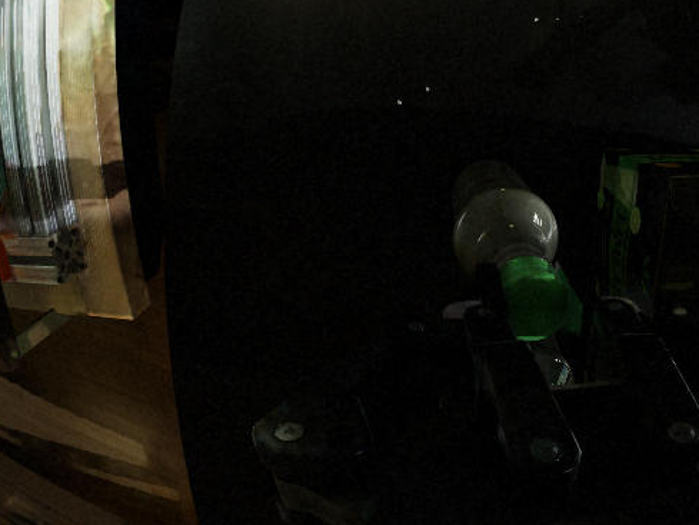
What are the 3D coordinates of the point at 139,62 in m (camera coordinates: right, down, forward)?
(-0.184, -0.165, 0.344)

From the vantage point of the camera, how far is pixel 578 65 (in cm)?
26.2

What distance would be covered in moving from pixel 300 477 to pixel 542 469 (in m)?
0.044

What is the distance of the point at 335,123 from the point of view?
31.0 centimetres

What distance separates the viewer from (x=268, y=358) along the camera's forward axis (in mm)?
393

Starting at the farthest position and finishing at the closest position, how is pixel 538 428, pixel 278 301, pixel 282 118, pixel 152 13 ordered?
1. pixel 152 13
2. pixel 278 301
3. pixel 282 118
4. pixel 538 428

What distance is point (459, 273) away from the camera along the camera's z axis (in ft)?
1.090

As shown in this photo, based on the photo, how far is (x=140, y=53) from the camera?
34.4 centimetres

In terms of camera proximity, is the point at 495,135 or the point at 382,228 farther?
the point at 382,228

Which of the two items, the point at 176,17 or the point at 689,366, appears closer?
the point at 689,366

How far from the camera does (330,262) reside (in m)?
0.349

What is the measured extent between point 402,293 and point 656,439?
0.936 ft

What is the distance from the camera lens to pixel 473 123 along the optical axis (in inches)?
11.48

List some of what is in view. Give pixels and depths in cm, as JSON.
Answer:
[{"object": "bottle", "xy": [496, 212], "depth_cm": 19.1}]

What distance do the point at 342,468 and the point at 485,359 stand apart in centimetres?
3.7

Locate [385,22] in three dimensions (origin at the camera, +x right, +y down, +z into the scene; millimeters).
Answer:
(19, -158, 278)

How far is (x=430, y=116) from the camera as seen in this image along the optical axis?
29.6 centimetres

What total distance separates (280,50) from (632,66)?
9.61 inches
